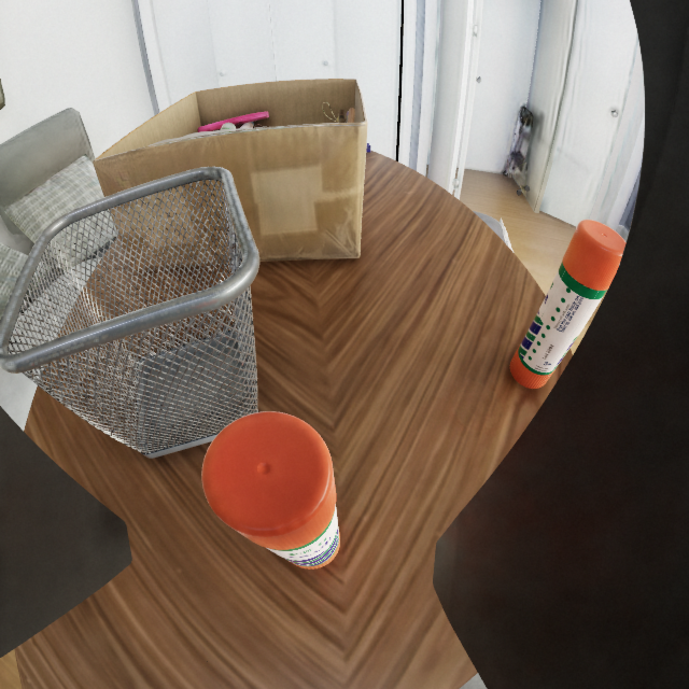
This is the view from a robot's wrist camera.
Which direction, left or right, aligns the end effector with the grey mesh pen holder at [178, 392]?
Left
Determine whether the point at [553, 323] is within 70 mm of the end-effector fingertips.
No
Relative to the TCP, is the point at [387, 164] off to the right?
Yes
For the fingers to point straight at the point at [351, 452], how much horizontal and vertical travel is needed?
20 mm right, then 4 mm up
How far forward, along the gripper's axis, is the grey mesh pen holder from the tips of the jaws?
Approx. 124 mm
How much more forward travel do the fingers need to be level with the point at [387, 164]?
Approx. 308 mm
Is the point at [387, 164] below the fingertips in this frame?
No
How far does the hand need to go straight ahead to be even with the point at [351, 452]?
Approx. 107 mm
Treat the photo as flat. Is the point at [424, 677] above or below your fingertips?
Below
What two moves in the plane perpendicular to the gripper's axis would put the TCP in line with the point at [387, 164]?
69 mm right, then 301 mm up
